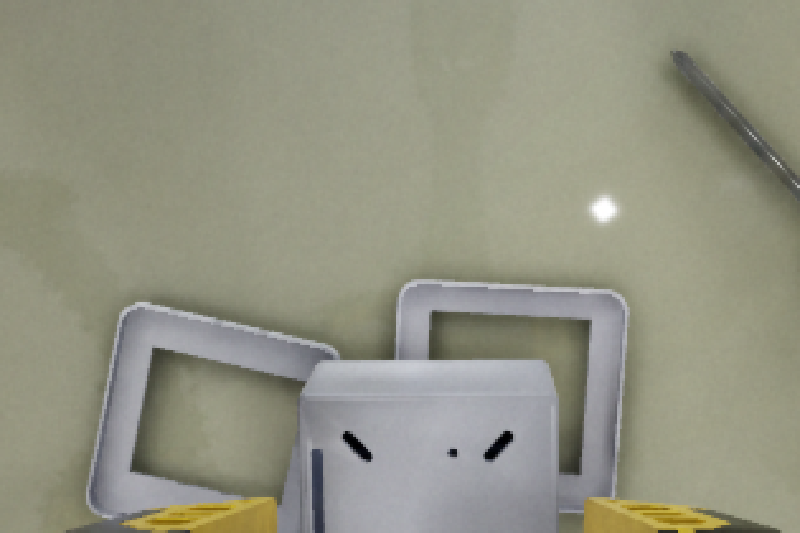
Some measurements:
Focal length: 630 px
I need to move sideways to line up with the spot at x=252, y=338, and the move is 71 millimetres to the left.
With the gripper as reference, the spot at x=379, y=412 sits to the left.
The camera sees the spot at x=379, y=412 at a depth of 201 millimetres.
